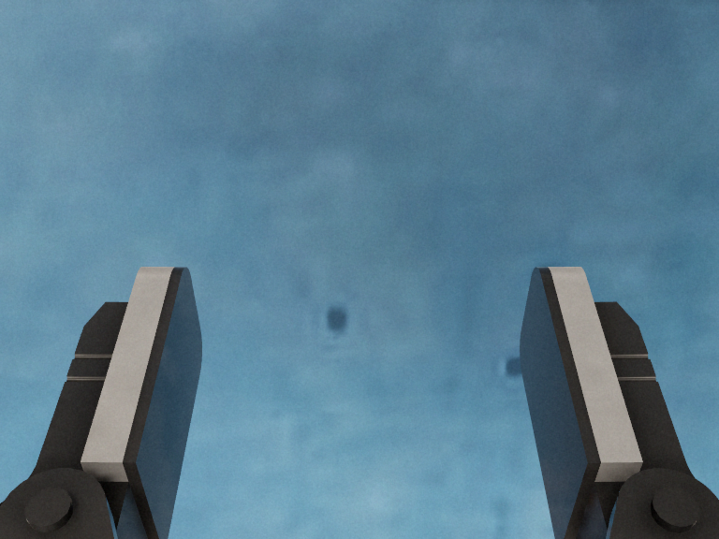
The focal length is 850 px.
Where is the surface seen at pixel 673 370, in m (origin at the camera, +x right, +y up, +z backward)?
(0.104, -0.033, -0.281)

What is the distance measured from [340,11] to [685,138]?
4.40 inches

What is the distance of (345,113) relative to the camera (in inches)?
10.18

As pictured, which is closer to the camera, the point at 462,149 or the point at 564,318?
the point at 564,318

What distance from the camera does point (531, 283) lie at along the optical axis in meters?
0.132

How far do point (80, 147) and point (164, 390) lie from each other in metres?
0.167

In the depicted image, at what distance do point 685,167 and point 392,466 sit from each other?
13.7cm

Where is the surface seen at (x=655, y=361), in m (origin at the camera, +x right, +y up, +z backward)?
(0.098, -0.030, -0.281)

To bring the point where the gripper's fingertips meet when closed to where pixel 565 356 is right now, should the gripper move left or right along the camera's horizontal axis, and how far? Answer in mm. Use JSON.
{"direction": "right", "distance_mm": 27}

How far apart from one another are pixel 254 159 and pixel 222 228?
0.025 meters

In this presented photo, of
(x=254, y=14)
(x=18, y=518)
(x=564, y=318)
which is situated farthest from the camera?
(x=254, y=14)

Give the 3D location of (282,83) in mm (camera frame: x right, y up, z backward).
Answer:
(-23, 56, -256)

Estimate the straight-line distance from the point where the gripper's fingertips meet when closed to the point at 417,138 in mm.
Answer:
137

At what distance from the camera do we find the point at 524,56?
25.4 cm

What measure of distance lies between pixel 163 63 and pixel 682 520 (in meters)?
0.208

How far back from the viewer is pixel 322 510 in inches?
11.69

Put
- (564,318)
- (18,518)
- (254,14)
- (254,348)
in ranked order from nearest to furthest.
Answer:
(18,518)
(564,318)
(254,14)
(254,348)

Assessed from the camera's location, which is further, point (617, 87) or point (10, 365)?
point (10, 365)

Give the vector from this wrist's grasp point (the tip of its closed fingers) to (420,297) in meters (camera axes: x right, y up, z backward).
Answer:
(0.020, -0.001, -0.142)

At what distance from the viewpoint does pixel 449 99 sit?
0.844 feet

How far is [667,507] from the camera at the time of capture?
0.094 m

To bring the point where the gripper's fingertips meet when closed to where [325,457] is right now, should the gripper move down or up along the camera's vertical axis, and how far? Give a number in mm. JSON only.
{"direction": "down", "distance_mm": 56}

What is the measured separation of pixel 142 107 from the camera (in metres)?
0.258

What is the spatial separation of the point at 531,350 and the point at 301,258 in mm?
147

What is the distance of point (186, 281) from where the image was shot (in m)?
0.129

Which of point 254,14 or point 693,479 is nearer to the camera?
point 693,479

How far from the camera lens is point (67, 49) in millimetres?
254
